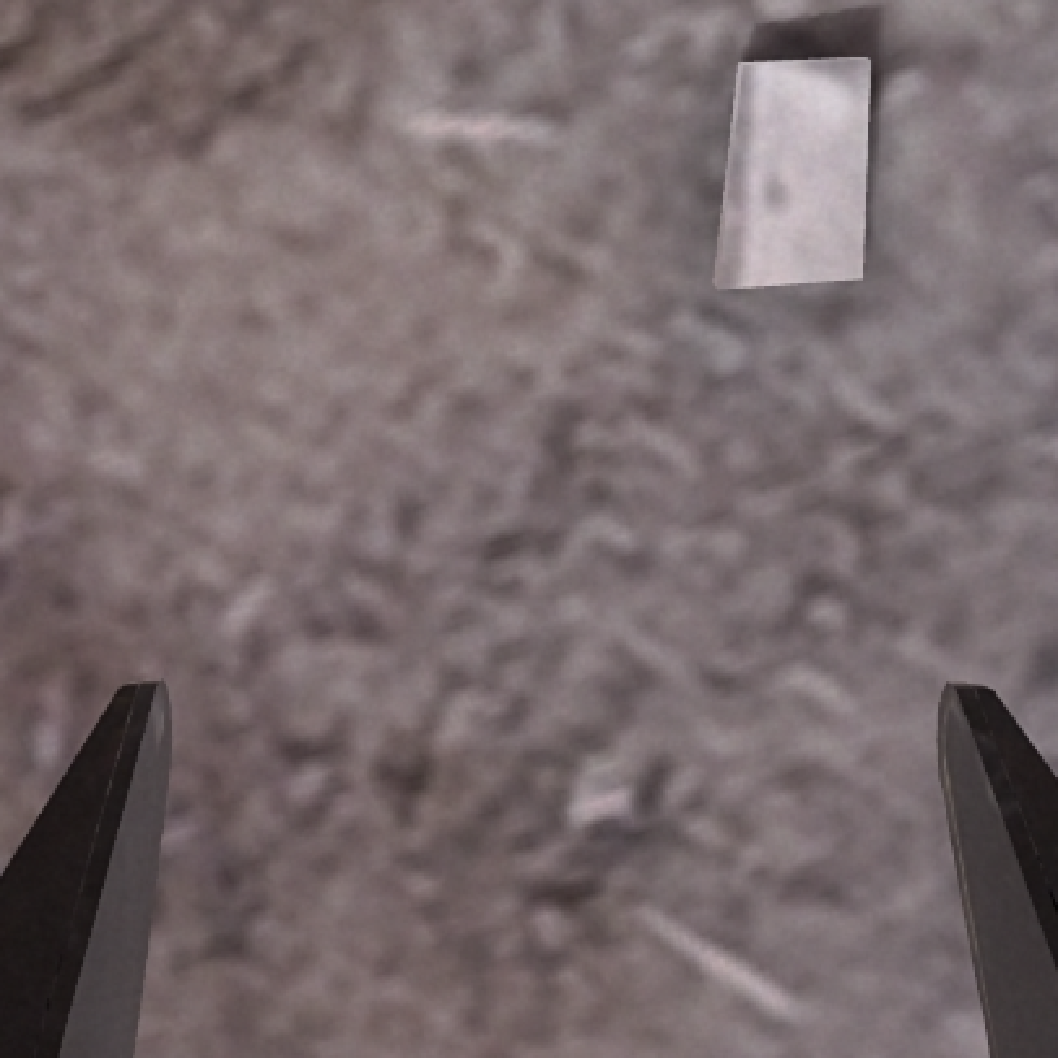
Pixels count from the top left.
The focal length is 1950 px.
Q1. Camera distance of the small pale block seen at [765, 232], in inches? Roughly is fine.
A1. 9 in

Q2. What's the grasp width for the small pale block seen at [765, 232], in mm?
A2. 16 mm

